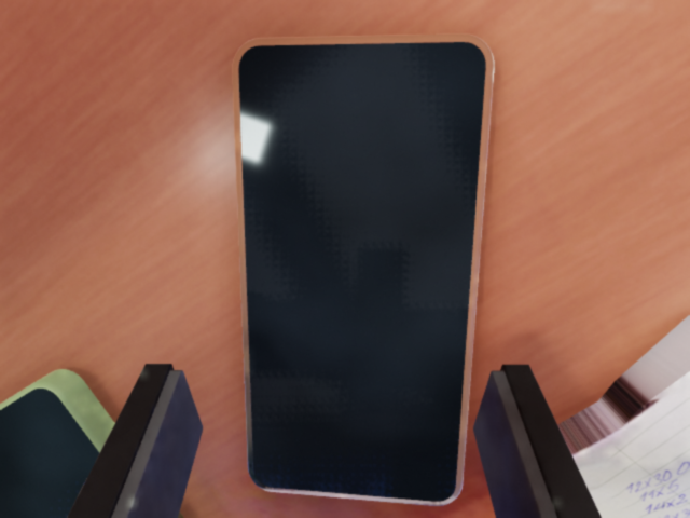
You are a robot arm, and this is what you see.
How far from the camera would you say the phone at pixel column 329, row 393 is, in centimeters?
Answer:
14.3 cm
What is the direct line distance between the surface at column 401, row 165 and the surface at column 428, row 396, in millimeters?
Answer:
74 mm
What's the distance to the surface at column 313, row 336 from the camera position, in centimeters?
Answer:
14.0 cm
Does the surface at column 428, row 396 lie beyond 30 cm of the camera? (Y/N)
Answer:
N
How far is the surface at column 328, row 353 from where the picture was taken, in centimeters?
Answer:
14.0 cm
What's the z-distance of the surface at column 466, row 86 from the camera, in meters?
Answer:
0.120 m
